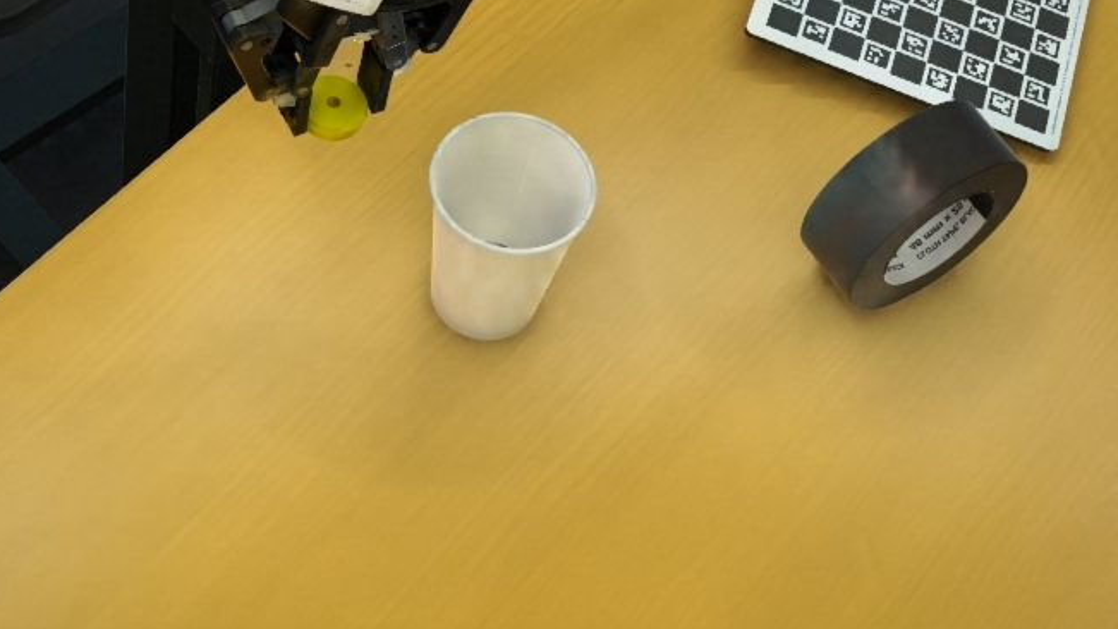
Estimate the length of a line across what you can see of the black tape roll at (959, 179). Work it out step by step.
Physical size ≈ 11.9 cm
Opposite edges: (828, 273), (997, 135)
Size in the image = sqrt((997 - 828)^2 + (273 - 135)^2) = 218 px
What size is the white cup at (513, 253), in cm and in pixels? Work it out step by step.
Physical size ≈ 12.6 cm
Opposite edges: (512, 111), (515, 333)
Size in the image = sqrt((515 - 512)^2 + (333 - 111)^2) = 222 px
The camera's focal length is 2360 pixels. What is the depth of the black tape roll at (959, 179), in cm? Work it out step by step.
Depth = focal length * physical size / size in the image = 2360 * 11.9 / 218 = 128.8 cm
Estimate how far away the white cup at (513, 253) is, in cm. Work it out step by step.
Depth = focal length * physical size / size in the image = 2360 * 12.6 / 222 = 133.9 cm
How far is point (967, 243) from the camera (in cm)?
134.4
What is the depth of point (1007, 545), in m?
1.27
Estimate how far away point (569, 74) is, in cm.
142.2
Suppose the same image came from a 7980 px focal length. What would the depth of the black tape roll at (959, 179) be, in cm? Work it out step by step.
Depth = focal length * physical size / size in the image = 7980 * 11.9 / 218 = 435.6 cm
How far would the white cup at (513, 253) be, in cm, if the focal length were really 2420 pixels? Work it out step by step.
Depth = focal length * physical size / size in the image = 2420 * 12.6 / 222 = 137.4 cm
